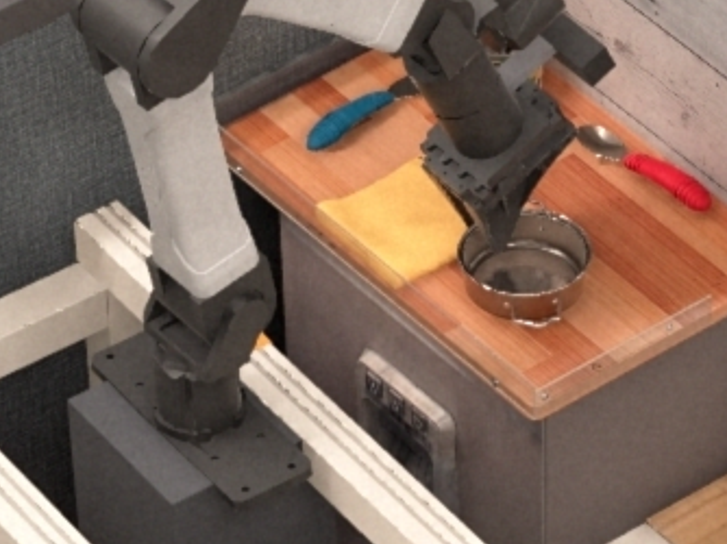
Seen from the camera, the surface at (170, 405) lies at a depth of 3.32 m.
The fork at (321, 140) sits 3.57 m from the camera.
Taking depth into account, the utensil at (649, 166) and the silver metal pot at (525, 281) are 0.15 m apart.
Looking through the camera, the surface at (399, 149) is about 3.58 m away.
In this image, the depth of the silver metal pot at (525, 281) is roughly 3.45 m.
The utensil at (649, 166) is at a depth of 3.52 m.
